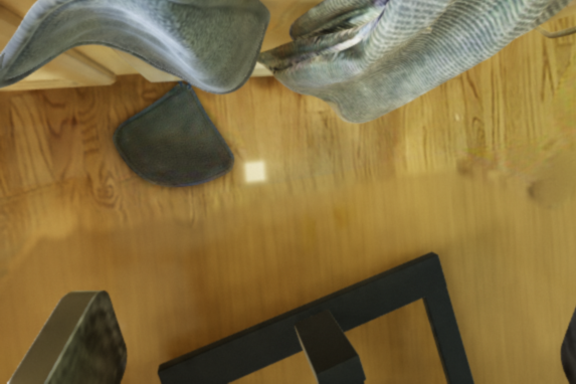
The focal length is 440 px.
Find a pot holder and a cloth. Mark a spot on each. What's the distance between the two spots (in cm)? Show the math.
Pot holder: pixel (192, 140), depth ≈ 91.4 cm
Cloth: pixel (215, 52), depth ≈ 27.4 cm
Gap across the image ≈ 21.0 cm
Depth gap = 91.4 - 27.4 = 64.0 cm
Distance = √(gap across the image² + depth gap²) = √(21.0² + 64.0²) = 67.4 cm
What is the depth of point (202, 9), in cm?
21.6
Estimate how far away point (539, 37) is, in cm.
114.3
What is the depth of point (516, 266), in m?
1.15
